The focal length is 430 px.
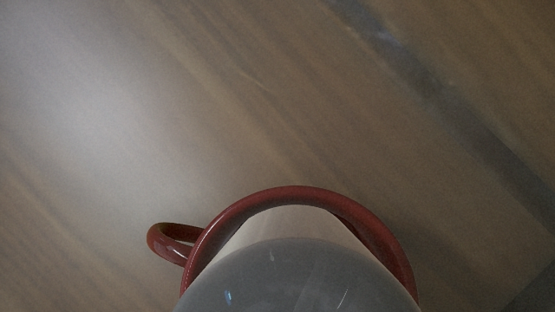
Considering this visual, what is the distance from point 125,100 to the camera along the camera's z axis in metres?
0.251

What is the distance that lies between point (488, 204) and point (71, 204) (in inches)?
9.29

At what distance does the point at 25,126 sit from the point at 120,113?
0.185 ft

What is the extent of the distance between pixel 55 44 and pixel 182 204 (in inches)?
4.72

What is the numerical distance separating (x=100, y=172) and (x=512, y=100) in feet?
0.776

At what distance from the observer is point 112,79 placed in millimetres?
251

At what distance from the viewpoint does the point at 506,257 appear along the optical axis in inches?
9.45

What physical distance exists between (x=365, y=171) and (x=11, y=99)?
0.209 m

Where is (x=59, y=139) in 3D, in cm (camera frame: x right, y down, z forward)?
(-12.6, -0.9, 25.2)

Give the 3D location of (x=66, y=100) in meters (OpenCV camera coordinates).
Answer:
(-0.123, -0.032, 0.252)

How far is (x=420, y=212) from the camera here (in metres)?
0.242

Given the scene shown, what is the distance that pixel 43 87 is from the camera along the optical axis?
253mm

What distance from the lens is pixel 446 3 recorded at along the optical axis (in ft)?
0.803

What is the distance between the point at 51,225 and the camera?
251 millimetres

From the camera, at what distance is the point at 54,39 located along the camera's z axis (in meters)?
0.253

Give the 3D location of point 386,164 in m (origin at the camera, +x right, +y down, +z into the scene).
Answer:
(0.061, 0.005, 0.244)

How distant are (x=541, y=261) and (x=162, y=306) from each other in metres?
0.212

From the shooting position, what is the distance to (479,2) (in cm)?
24.4
